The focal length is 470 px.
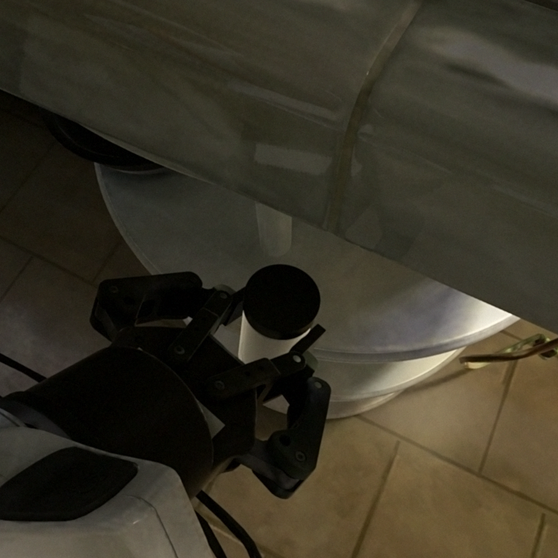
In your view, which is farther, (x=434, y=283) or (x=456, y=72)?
(x=434, y=283)

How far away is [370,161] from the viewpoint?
0.379 ft

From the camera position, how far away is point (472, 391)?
98.7cm

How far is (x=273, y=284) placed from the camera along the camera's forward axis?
27.1cm

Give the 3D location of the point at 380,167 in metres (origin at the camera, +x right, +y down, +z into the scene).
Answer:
(0.025, -0.027, 0.116)

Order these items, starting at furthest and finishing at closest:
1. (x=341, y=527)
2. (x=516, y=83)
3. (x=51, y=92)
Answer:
(x=341, y=527) → (x=51, y=92) → (x=516, y=83)

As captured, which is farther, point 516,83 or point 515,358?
point 515,358

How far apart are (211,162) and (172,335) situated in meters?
0.107

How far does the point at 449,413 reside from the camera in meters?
0.971

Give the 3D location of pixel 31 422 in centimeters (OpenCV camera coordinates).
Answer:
(-8.1, 4.7, 15.5)

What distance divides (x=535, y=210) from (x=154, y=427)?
135 mm

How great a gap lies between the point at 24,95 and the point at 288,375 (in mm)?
171

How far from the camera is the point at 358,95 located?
0.348ft

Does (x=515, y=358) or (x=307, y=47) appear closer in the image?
(x=307, y=47)

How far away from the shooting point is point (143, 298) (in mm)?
247

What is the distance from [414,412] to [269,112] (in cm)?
95.6

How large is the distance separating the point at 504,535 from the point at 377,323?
0.738m

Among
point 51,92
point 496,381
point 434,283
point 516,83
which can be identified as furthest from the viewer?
point 496,381

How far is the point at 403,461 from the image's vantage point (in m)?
0.938

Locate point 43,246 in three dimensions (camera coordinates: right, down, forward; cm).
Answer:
(-55.4, -7.7, 112.4)

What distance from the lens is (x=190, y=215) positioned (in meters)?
0.458

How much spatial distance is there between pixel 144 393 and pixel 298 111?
0.113m

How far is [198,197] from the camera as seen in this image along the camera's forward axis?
46.5 centimetres
